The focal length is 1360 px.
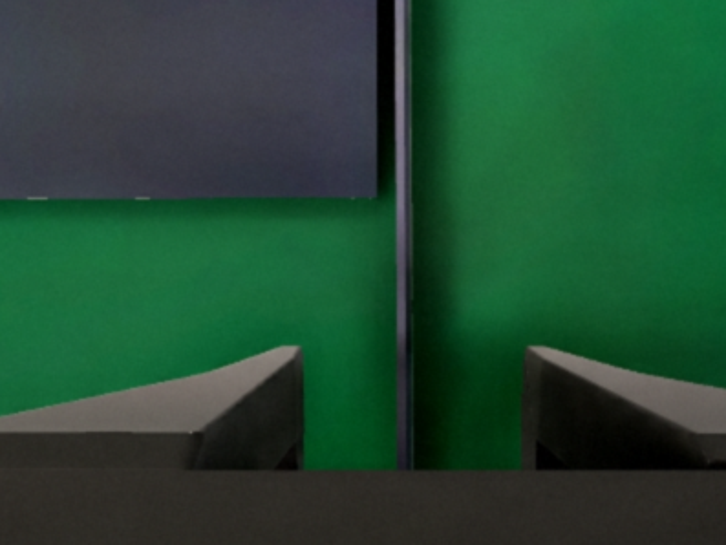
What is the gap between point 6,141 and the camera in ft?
0.62

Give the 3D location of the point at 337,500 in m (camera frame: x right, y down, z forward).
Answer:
(-0.002, 0.015, 0.087)

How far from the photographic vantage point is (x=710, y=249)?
0.19 metres

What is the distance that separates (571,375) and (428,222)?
0.06 m

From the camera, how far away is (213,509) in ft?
0.28

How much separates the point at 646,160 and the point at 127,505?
0.401 feet

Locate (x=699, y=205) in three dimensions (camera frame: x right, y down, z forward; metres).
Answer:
(0.048, -0.009, 0.192)

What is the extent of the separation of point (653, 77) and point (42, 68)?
3.36 inches

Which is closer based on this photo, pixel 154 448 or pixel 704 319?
pixel 154 448

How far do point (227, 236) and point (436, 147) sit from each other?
1.26 inches

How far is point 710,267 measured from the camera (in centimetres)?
19.2

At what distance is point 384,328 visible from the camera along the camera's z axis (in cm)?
19.1

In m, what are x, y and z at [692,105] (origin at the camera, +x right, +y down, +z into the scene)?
(0.047, -0.024, 0.192)

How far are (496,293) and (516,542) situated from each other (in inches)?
4.25

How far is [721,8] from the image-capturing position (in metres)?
0.19

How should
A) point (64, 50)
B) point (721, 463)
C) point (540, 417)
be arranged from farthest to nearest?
point (64, 50) > point (540, 417) > point (721, 463)

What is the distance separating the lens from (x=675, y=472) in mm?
89

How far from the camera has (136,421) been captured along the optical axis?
0.10 metres

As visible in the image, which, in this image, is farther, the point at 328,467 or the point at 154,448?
the point at 328,467

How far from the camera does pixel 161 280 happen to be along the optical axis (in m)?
0.19

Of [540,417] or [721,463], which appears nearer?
[721,463]

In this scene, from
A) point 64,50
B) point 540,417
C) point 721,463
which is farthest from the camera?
point 64,50
